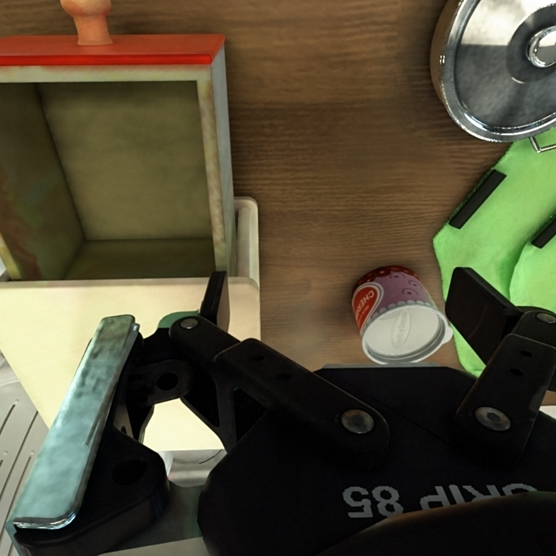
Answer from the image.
range to the pot at column 446, row 20: 0.213 meters
range the spot at column 263, row 124 to the pot at column 446, row 20: 0.114 meters
estimated depth of the can at column 376, row 284: 0.313 meters
the spot at column 293, row 466 distance to camera: 0.070 meters
Distance (the can at column 376, row 284, the spot at column 131, row 334): 0.243 meters
